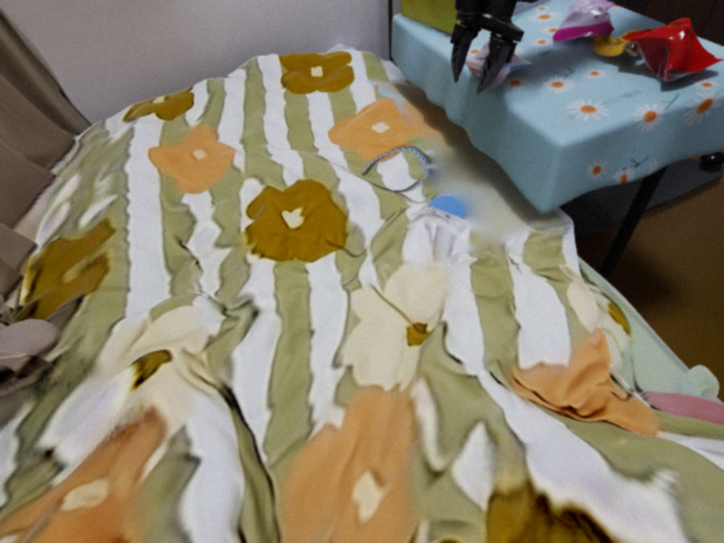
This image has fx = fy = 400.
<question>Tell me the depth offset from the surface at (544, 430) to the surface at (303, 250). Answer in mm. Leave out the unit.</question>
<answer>363</answer>
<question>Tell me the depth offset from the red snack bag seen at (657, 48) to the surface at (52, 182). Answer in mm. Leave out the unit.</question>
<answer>405</answer>
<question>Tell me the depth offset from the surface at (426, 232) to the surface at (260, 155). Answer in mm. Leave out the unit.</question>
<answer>263</answer>
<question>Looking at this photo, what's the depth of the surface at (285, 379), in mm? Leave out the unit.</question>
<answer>626</answer>
